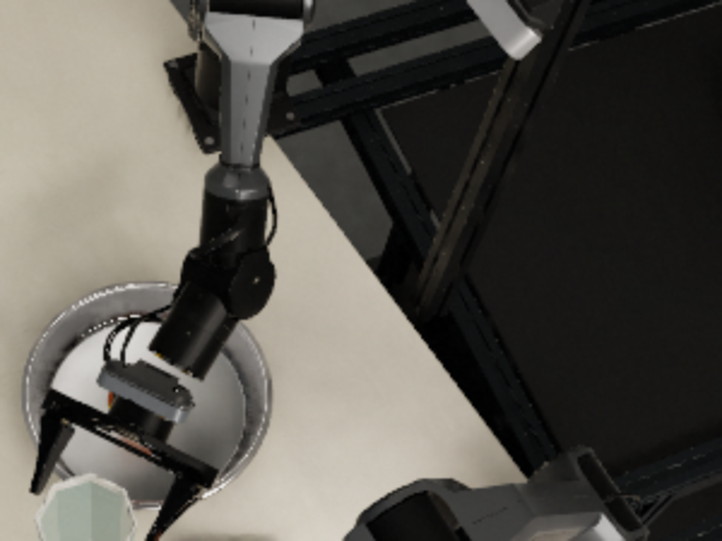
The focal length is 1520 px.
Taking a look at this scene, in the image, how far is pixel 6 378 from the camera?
1.470m

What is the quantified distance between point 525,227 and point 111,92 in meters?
0.471

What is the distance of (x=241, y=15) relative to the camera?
4.022 ft

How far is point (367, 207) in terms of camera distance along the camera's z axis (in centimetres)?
251.4

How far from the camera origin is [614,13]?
5.875 ft

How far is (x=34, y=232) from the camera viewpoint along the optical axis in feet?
5.093

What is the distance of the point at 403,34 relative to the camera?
175.5 cm

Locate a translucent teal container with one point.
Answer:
[104,515]

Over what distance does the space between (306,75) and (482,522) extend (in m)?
1.638

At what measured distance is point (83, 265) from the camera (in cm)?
154.3

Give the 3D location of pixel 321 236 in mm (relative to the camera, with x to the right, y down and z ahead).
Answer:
(-42, -35, 1602)

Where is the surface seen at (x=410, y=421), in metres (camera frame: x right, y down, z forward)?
(0.049, 0.151, 1.516)

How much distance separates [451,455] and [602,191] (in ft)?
1.230

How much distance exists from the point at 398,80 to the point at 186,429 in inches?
18.78

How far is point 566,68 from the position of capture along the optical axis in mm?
1773
